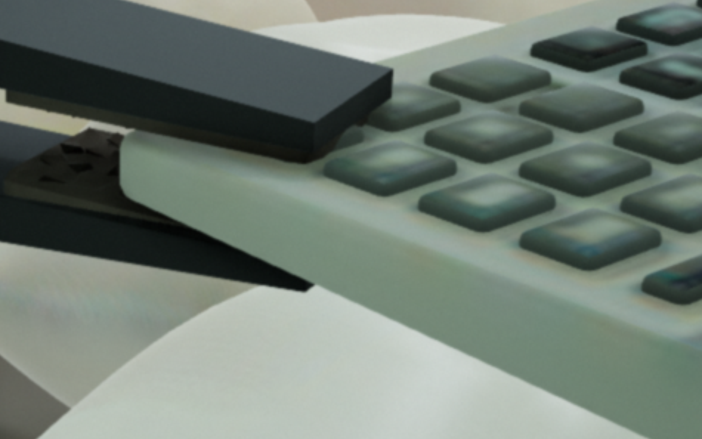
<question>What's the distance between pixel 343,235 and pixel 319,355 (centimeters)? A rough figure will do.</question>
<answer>23</answer>
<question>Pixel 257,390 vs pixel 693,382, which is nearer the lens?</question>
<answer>pixel 693,382</answer>
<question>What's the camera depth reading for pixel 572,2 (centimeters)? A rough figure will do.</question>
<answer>105</answer>
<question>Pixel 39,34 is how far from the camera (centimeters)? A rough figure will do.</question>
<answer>39</answer>
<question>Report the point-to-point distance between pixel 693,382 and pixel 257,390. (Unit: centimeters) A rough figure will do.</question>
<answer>27</answer>
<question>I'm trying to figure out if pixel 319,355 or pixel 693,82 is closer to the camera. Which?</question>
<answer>pixel 693,82</answer>
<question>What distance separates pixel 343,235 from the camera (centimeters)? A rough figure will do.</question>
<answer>36</answer>
